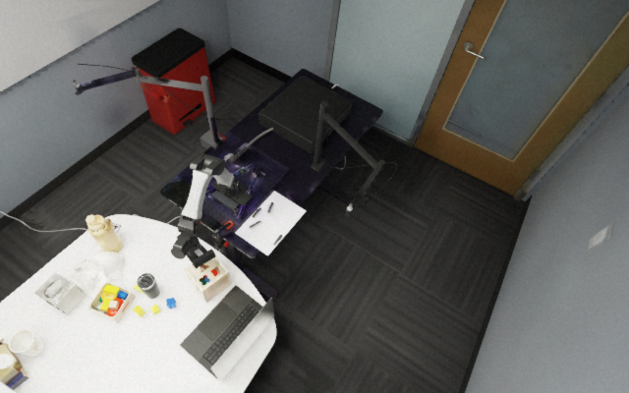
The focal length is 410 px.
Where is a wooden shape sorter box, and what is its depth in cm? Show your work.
Position in the image: (222, 282)
Opposite edges: (194, 286), (222, 264)
Size in pixels = sqrt((222 - 194)**2 + (286 - 264)**2) = 36 px
Actual size ~ 15.1 cm
Depth = focal length * actual size / size in pixels = 410 * 15.1 / 36 = 172.0 cm
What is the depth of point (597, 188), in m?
2.001
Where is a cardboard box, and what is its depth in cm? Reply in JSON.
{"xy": [12, 375], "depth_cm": 155.0}
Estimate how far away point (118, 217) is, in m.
2.051
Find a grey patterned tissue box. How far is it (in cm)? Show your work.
Position in the image: (56, 283)
Opposite edges: (45, 281), (77, 304)
Size in pixels = sqrt((77 - 45)**2 + (304 - 281)**2) = 39 px
Actual size ~ 16.4 cm
Depth = focal length * actual size / size in pixels = 410 * 16.4 / 39 = 172.4 cm
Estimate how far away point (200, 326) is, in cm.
177.4
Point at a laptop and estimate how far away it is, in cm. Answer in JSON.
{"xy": [249, 320], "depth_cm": 180.5}
